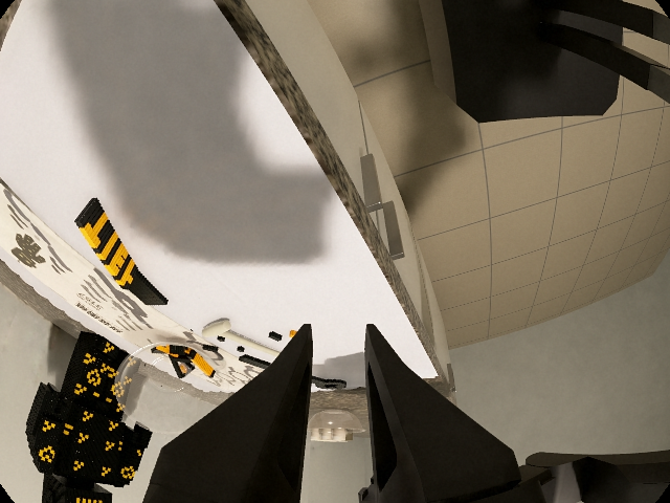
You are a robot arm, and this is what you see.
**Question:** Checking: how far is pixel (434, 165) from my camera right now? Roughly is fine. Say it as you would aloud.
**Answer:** forty inches

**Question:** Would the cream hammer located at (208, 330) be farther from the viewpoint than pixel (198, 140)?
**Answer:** yes

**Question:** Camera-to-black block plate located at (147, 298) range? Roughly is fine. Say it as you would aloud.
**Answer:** nine inches

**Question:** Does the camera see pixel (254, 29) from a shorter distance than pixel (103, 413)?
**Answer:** yes

